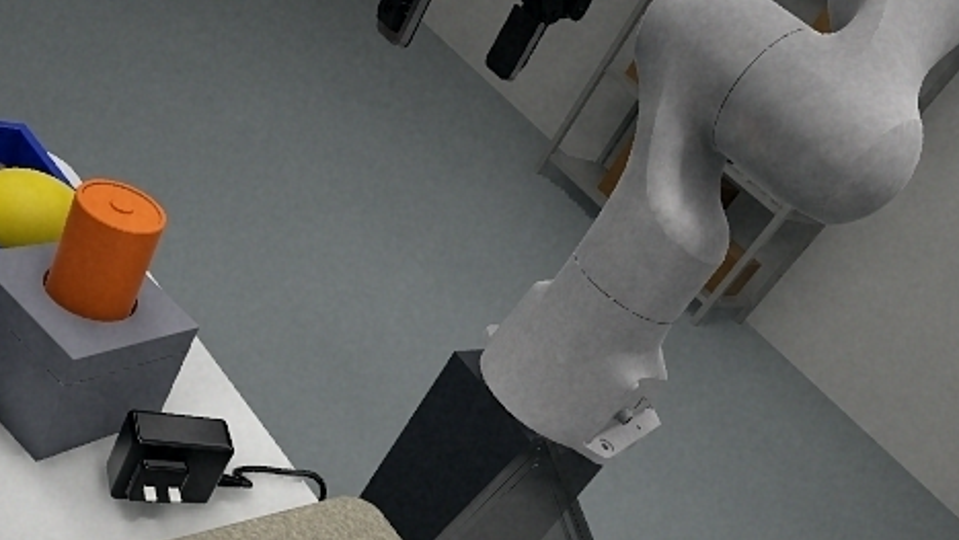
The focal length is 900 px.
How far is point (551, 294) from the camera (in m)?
0.807
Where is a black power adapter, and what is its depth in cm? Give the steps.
Position in the image: (198, 465)
Endpoints: (109, 455), (233, 455)
Apparent span = 233 - 109 = 124 px
Physical span ≈ 7.1 cm
Depth = focal length * physical span / apparent span = 900 * 7.1 / 124 = 51.5 cm
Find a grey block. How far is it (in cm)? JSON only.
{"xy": [52, 409], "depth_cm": 49.3}
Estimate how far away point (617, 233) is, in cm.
74.8
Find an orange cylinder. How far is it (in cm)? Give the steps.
Position in the image: (116, 257)
Endpoints: (83, 318), (128, 185)
Apparent span = sqrt((128 - 83)^2 + (318 - 185)^2) = 140 px
Physical span ≈ 7.9 cm
Depth = focal length * physical span / apparent span = 900 * 7.9 / 140 = 50.8 cm
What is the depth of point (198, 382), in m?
0.635
